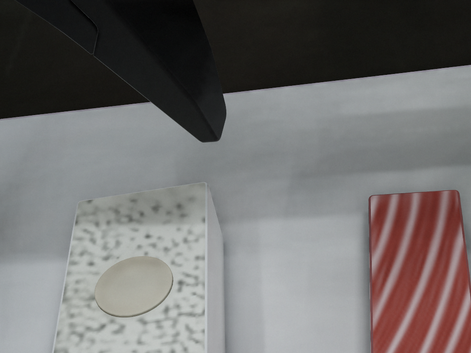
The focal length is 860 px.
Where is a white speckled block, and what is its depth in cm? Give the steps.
Location: (137, 337)
Endpoints: (59, 310), (224, 310)
Span in pixels = 224 - 59 = 165 px
Actual span ~ 4.1 cm
Depth = focal length * actual span / span in pixels = 860 * 4.1 / 165 = 21.4 cm
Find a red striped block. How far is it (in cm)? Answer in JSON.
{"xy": [427, 331], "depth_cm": 20.2}
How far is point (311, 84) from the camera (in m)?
0.300
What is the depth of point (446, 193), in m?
0.235
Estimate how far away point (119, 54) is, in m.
0.152
